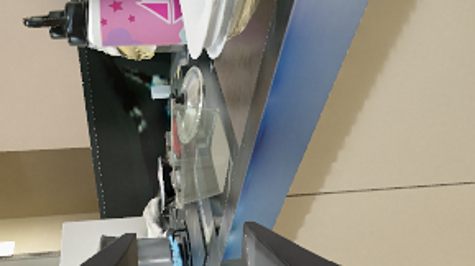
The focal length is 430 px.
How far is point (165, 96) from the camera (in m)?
1.185
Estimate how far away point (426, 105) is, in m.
0.492
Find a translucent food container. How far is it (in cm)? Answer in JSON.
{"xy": [193, 179], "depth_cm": 64.1}
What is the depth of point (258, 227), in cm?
9.1
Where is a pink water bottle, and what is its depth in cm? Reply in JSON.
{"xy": [150, 20], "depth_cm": 59.1}
